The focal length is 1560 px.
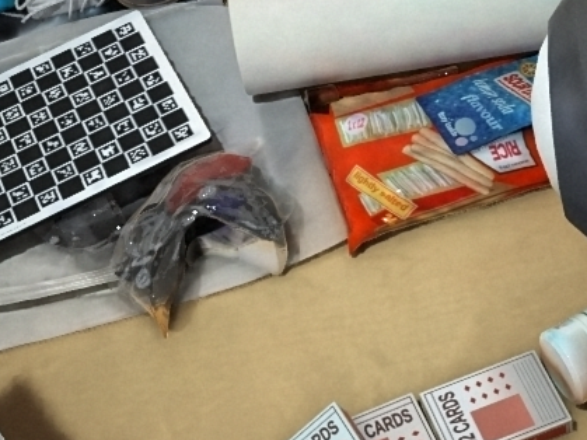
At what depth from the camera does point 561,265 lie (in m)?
1.195

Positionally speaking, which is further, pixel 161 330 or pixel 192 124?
pixel 192 124

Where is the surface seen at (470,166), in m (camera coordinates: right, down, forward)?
(0.139, -0.043, 1.231)

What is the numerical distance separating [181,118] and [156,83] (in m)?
0.056

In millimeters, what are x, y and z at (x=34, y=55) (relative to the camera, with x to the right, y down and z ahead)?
(-234, -149, 1421)

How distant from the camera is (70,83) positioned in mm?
1368

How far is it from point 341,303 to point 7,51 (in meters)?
0.425

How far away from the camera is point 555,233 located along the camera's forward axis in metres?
1.216

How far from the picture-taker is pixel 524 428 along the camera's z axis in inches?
42.85

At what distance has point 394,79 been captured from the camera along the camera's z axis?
52.76 inches

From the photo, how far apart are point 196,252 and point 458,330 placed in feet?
0.728

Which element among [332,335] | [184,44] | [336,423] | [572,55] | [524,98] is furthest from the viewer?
[184,44]

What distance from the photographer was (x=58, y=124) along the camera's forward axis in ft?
4.384

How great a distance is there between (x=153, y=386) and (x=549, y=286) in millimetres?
310

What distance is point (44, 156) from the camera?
131.3 cm

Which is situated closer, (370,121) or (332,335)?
(332,335)

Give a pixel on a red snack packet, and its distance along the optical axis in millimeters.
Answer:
[426,181], 1229 millimeters

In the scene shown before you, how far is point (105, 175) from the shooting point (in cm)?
127.7
